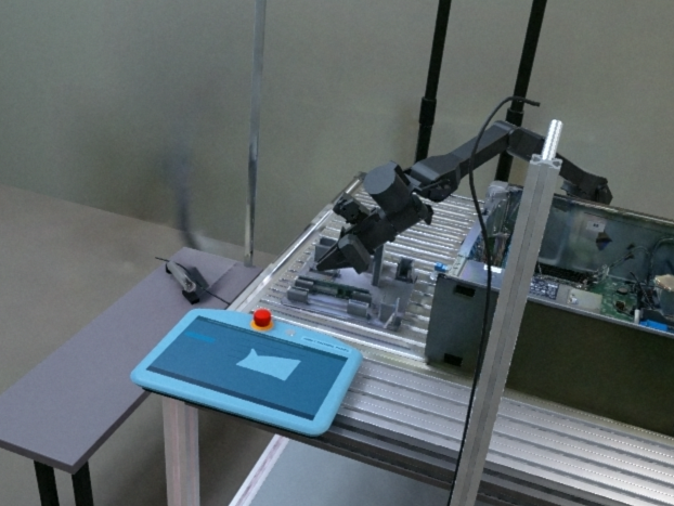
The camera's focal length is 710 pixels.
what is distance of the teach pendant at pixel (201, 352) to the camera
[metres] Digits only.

1.08

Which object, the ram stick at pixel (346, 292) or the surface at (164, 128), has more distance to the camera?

surface at (164, 128)

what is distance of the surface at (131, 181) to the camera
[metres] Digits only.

2.84

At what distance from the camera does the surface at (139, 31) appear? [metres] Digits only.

2.53

